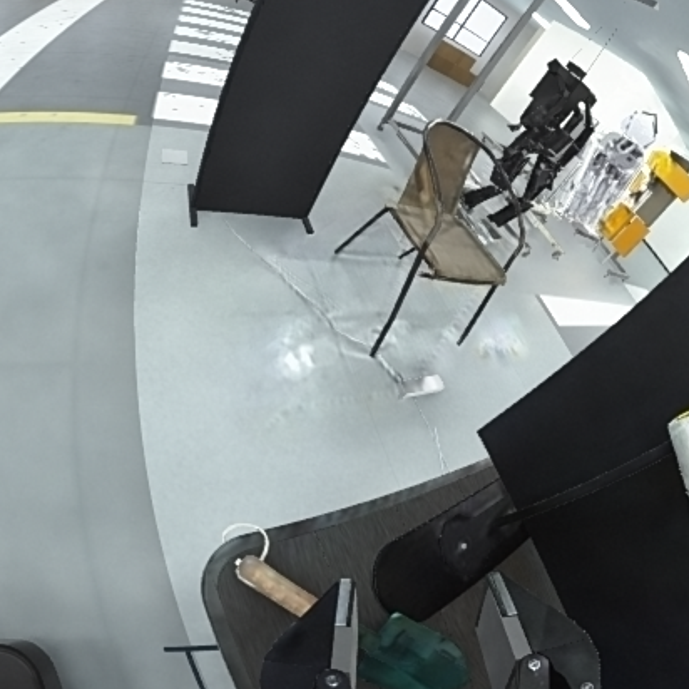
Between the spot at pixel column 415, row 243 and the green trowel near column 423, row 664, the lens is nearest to the green trowel near column 423, row 664.
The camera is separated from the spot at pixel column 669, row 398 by 23.0 cm.
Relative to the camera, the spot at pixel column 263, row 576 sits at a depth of 23.0 cm.
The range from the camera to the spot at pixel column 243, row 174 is 140.1 cm.
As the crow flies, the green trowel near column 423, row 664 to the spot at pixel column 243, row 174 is 155.4 cm.
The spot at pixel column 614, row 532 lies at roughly 27.0 cm from the camera.
